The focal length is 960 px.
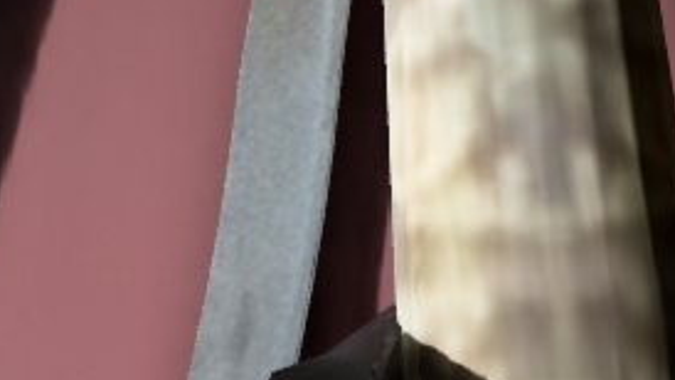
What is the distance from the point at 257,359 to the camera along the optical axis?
172mm

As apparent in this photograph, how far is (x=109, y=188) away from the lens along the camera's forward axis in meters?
0.208

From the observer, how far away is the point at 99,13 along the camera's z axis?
22.9cm

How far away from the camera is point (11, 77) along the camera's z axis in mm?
226

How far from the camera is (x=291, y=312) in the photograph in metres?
0.175

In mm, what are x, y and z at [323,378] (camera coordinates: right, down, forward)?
(-1, 20, 100)

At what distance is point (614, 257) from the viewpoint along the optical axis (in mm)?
104

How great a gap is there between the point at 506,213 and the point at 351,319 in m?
0.080

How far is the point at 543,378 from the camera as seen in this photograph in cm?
9.9

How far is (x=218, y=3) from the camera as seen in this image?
0.224 m

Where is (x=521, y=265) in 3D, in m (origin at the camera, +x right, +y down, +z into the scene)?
(0.020, 0.008, 0.105)

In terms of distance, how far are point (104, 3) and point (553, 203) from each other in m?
0.151

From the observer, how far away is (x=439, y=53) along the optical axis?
122 mm

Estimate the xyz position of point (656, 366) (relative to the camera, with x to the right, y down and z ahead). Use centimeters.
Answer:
(3.5, 1.9, 9.9)
